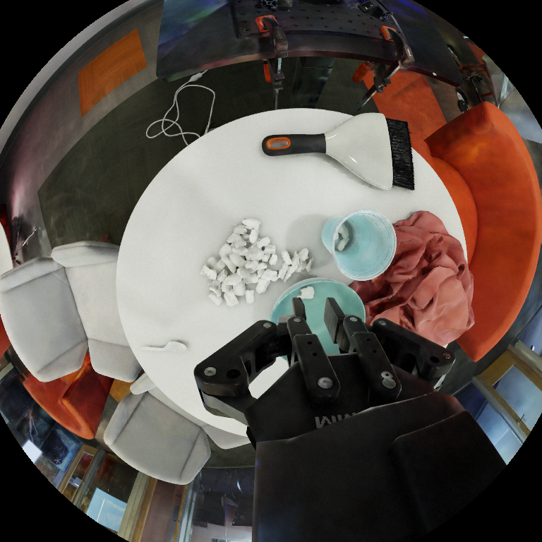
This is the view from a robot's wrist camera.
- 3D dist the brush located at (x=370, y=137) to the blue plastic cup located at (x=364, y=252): 199mm
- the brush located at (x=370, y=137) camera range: 277mm
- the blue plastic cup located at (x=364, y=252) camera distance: 312mm
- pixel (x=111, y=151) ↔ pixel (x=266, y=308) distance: 1394mm
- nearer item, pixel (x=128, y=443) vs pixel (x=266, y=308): pixel (x=266, y=308)
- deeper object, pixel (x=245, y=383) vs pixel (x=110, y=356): pixel (x=110, y=356)
